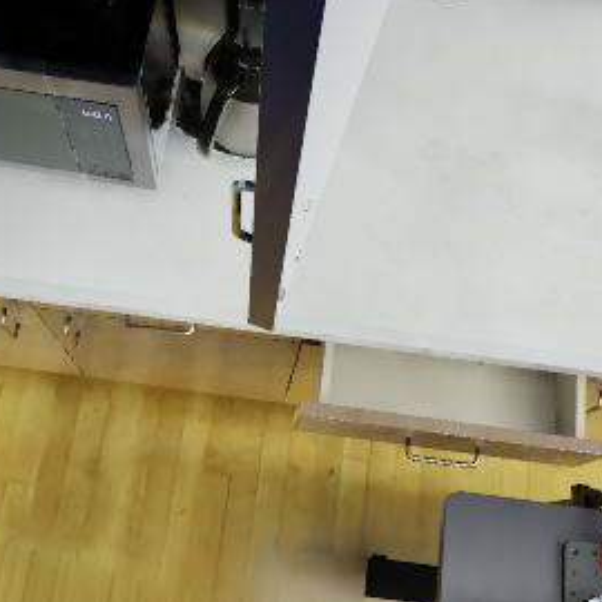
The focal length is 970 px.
How much distance separates the camera from point column 594, row 23?
[1] 10.6 m [2] 1.5 m [3] 5.5 m [4] 2.9 m
=> 2
Which one is deeper in the image, point column 382, row 478 or point column 353, row 235?
[1] point column 382, row 478 [2] point column 353, row 235
=> 1
Camera-to-point column 389, row 224 range?
[1] 0.8 m [2] 1.4 m
=> 2
